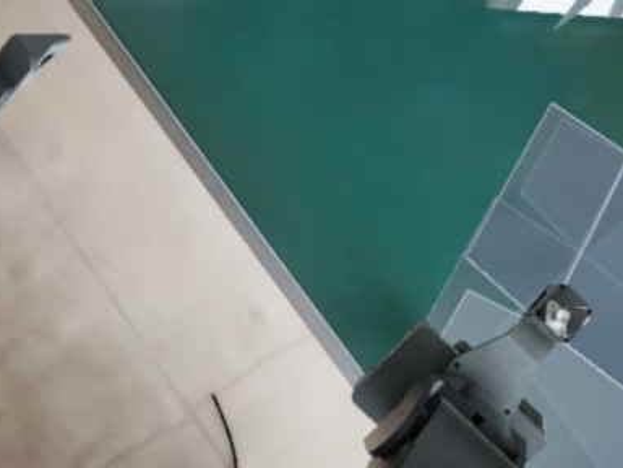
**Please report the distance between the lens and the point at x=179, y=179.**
1.76 m

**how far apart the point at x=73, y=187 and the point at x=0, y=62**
0.97 m

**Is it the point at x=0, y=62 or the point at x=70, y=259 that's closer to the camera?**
the point at x=0, y=62

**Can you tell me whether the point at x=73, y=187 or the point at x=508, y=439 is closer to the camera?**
the point at x=508, y=439

